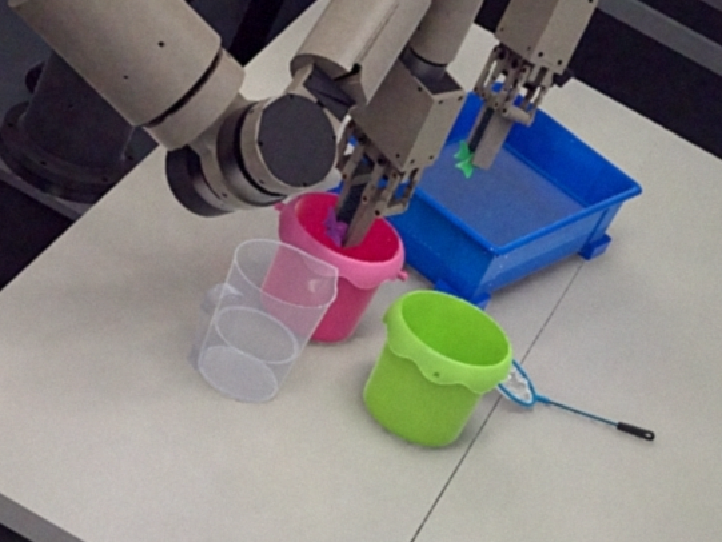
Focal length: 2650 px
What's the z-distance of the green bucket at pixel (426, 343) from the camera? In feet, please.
7.7ft
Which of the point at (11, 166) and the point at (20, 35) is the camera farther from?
the point at (20, 35)
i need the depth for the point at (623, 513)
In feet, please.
7.7ft
